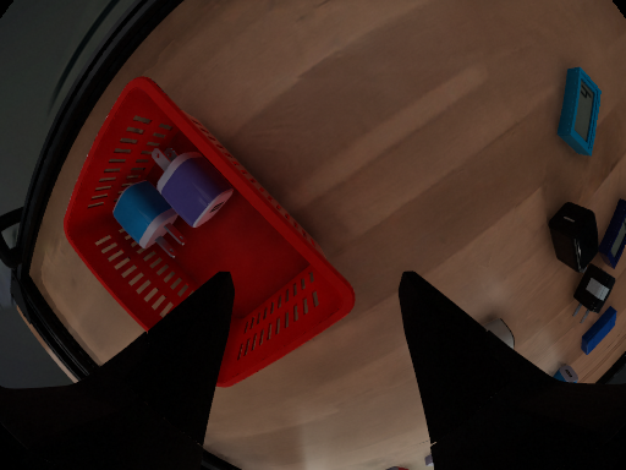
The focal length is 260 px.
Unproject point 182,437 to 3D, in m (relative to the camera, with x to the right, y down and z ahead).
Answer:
(-0.031, 0.049, 0.044)

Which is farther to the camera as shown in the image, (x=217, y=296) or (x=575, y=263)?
(x=575, y=263)

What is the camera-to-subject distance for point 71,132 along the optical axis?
0.13 m

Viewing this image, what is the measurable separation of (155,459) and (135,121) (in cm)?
13.5

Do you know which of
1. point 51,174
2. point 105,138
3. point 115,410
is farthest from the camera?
point 51,174

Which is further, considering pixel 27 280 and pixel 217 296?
pixel 27 280

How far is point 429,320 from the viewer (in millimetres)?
61

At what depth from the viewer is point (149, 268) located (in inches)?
5.77

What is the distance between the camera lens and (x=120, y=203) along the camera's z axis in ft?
0.41

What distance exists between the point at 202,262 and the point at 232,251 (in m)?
0.03

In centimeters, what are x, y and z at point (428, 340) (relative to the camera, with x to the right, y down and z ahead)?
(3.1, 2.8, 6.1)

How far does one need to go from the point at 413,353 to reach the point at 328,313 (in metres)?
0.05

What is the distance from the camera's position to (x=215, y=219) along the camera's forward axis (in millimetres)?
155

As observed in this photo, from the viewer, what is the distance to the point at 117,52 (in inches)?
4.22

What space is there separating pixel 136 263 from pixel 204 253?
1.86 inches

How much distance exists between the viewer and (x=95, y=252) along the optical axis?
120 millimetres

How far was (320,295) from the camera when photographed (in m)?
0.13

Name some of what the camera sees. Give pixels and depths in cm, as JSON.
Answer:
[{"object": "blue rectangular box", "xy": [591, 339], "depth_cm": 16.4}, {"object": "black charger plug", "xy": [591, 298], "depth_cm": 13.4}, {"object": "blue charger plug", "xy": [144, 222], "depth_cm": 12.7}, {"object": "purple charger plug", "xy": [195, 175], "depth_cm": 11.8}]
